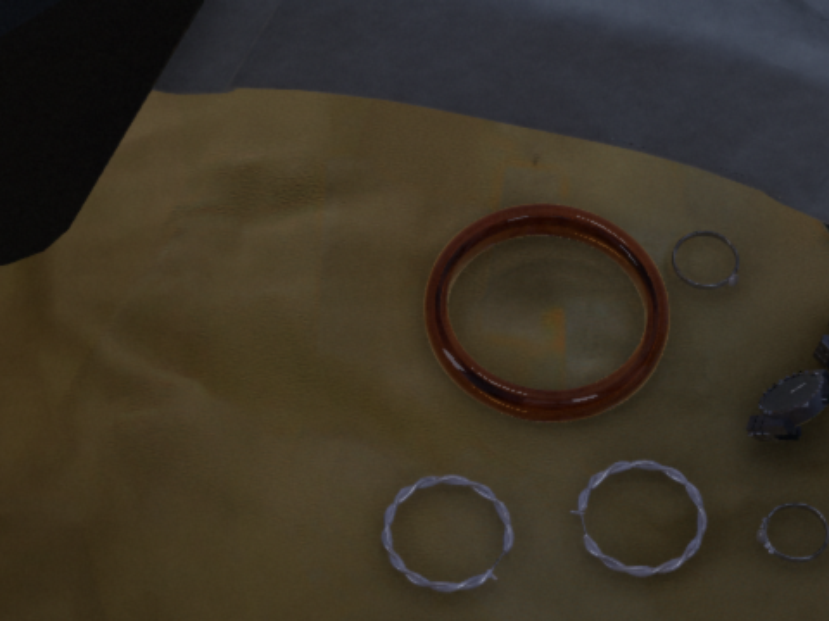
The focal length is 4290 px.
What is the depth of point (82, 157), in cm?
91.0
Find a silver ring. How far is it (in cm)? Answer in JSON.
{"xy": [760, 533], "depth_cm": 127.0}
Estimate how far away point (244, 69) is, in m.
0.909
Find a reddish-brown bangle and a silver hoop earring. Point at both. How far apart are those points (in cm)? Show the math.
Reddish-brown bangle: at (534, 214), depth ≈ 131.6 cm
Silver hoop earring: at (600, 478), depth ≈ 128.0 cm
Offset in the image plane ≈ 8.2 cm
Depth offset = 131.6 − 128.0 = 3.6 cm
Distance = √(offset in the image plane² + depth offset²) = √(8.2² + 3.6²) = 9.0 cm
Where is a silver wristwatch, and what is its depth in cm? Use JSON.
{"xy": [788, 420], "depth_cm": 127.1}
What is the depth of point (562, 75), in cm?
92.0
